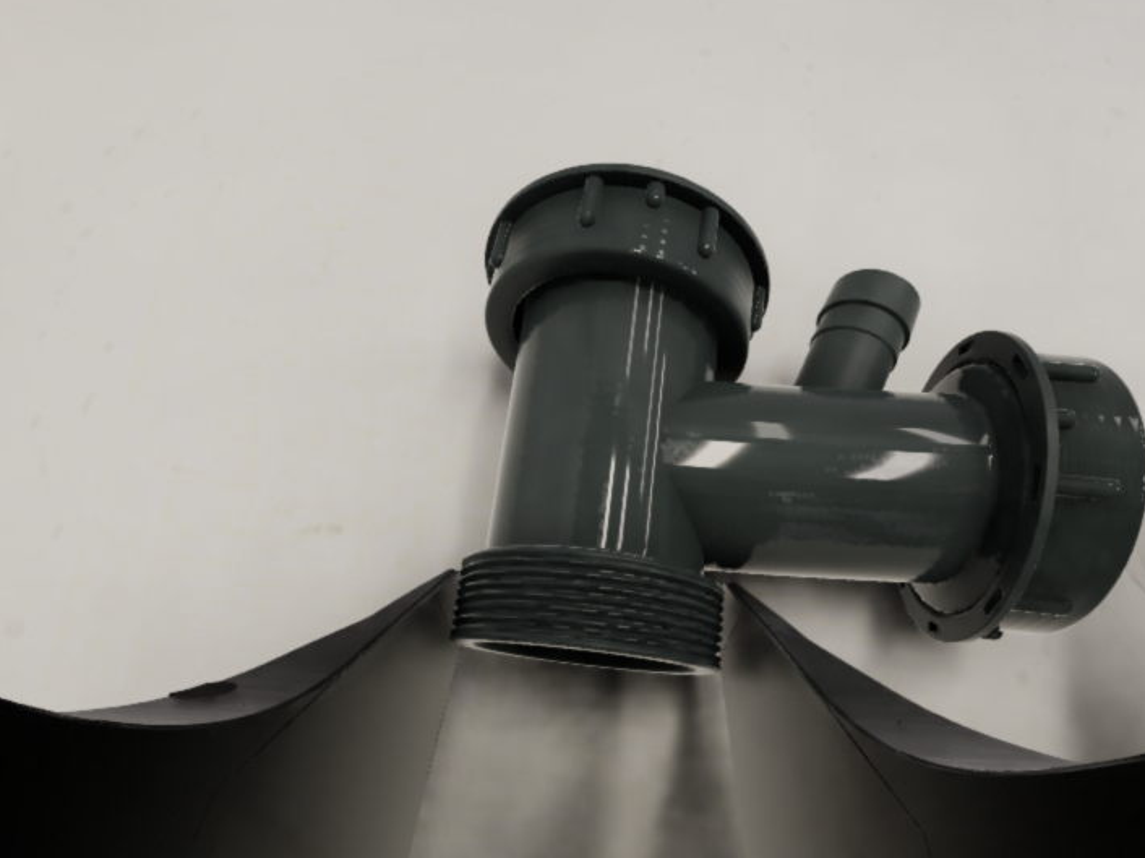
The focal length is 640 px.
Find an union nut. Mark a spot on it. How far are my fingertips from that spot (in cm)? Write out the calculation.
Where the fingertips would meet: pixel (591, 563), depth ≈ 14.2 cm
Union nut: pixel (1066, 574), depth ≈ 11.9 cm
Forward = object depth - fingertip depth = 11.9 - 14.2 = -2.3 cm
Right of the fingertips ≈ 8.9 cm
Down from the fingertips ≈ 0.1 cm
Straight-line distance = sqrt(forward^2 + right^2 + down^2) = sqrt((-2.3)^2 + 8.9^2 + 0.1^2) = 9.2 cm
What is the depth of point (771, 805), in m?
0.101
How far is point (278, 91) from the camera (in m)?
0.227
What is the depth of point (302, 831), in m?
0.079
